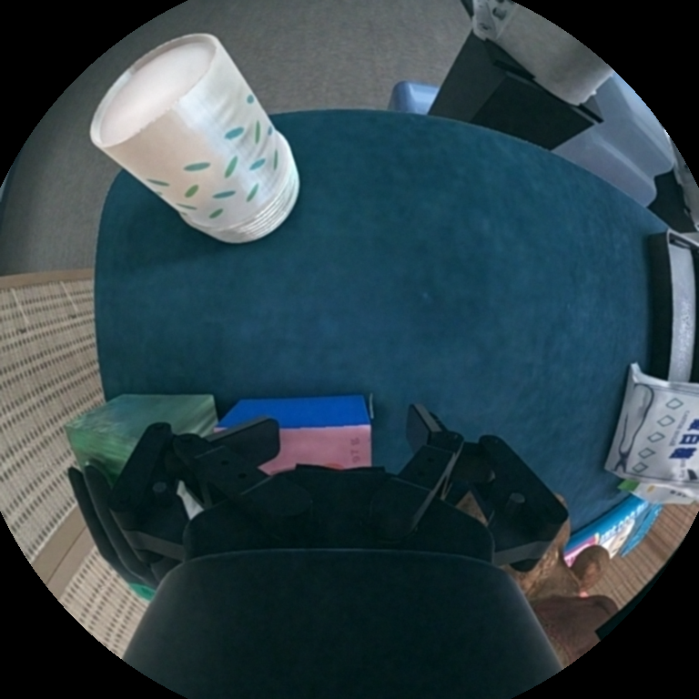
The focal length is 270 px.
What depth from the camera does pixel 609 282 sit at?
16.5 cm

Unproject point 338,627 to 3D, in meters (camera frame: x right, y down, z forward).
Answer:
(-0.001, 0.026, 0.015)

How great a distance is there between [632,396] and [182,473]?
1.290ft

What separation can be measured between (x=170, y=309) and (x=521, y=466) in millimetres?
217

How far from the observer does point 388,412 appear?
0.573 ft

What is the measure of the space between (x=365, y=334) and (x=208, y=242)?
0.122 m

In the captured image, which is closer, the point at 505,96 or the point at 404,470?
the point at 404,470

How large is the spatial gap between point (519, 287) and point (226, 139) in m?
0.196

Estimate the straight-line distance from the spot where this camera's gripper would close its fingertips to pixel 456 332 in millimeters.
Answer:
93

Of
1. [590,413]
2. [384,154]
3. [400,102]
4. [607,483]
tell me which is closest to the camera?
[384,154]

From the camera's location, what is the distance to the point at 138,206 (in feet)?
0.459

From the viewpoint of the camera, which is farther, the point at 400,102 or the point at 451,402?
the point at 400,102

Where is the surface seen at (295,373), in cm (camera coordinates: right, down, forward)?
(-3.5, 1.5, 16.7)

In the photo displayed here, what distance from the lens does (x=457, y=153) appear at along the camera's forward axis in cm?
14.5

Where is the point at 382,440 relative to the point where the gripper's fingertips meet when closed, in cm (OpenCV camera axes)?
(2.9, 2.6, 2.6)

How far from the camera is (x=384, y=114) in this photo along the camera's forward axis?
0.452 feet

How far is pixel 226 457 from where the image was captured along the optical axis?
7.3 centimetres

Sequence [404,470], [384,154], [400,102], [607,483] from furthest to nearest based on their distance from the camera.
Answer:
[400,102], [607,483], [384,154], [404,470]

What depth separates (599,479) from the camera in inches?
8.27

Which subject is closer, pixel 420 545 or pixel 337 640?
pixel 337 640

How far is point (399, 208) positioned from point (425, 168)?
3.9 centimetres

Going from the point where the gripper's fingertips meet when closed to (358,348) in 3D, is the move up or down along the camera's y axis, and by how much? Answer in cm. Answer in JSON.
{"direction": "up", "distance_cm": 3.9}

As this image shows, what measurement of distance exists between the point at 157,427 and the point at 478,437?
0.207 metres

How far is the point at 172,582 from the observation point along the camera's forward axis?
0.068ft

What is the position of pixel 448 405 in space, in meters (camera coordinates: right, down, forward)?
(0.070, 0.040, 0.176)

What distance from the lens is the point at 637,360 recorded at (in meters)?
0.183

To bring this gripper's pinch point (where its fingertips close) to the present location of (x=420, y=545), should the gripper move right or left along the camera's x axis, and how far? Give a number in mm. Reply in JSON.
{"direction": "right", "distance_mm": 23}
